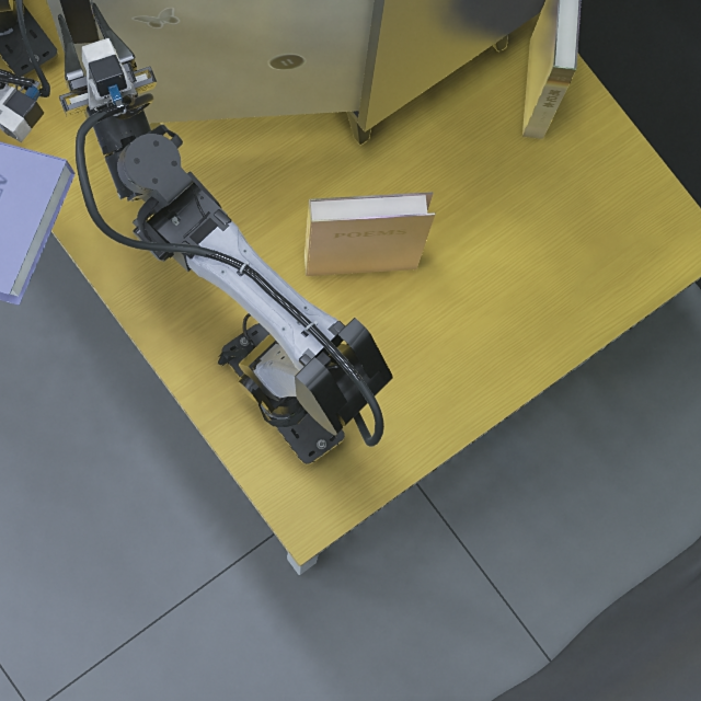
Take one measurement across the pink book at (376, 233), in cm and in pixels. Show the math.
Physical span ≈ 16.1 cm
Opposite edges: (305, 237), (430, 230)
Span in pixels = sqrt((430 - 305)^2 + (237 - 230)^2) = 125 px
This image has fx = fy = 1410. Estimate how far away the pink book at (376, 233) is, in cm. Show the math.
Distance from the camera = focal length * physical span / span in pixels = 1410 * 16.1 / 125 = 181.6 cm
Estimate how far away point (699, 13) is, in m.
2.221
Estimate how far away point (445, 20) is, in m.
1.742
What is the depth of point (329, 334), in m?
1.495
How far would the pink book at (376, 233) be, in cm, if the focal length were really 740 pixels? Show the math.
Distance from the camera = focal length * physical span / span in pixels = 740 * 16.1 / 125 = 95.3 cm
